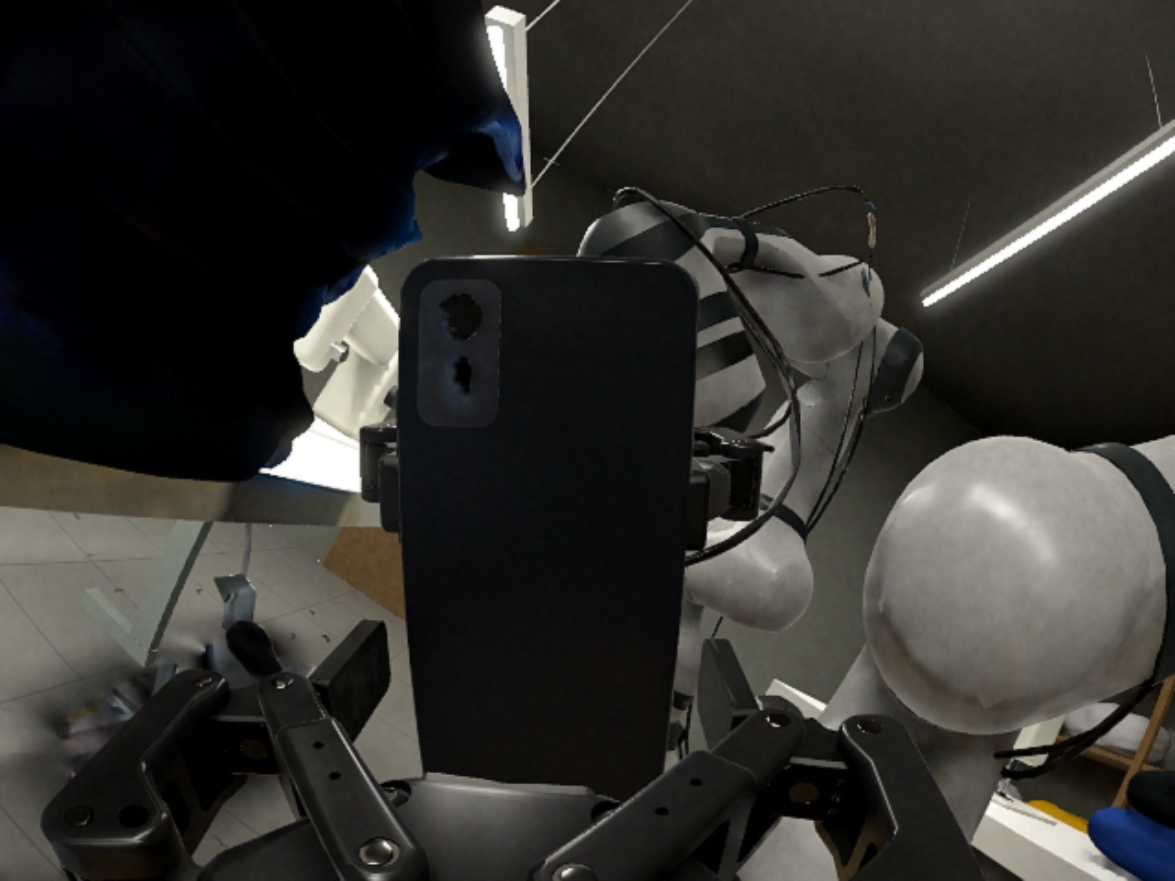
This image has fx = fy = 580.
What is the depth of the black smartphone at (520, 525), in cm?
15.2
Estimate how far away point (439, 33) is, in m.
0.185
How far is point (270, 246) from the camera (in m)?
0.199
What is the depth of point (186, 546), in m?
1.047
